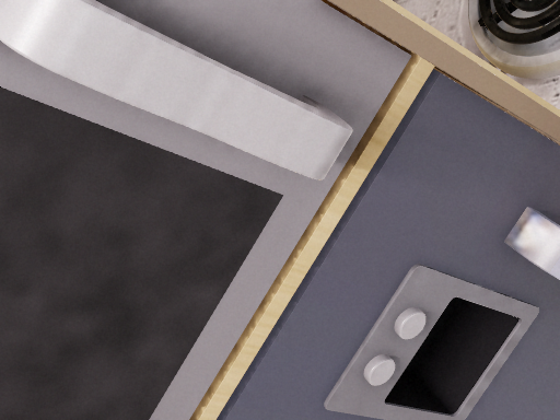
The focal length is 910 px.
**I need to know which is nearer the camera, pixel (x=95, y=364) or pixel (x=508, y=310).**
Pixel (x=95, y=364)

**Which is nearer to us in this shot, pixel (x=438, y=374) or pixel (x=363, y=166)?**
Pixel (x=363, y=166)

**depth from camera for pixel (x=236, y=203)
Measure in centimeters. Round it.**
44 cm

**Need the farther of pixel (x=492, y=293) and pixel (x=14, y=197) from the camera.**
Pixel (x=492, y=293)

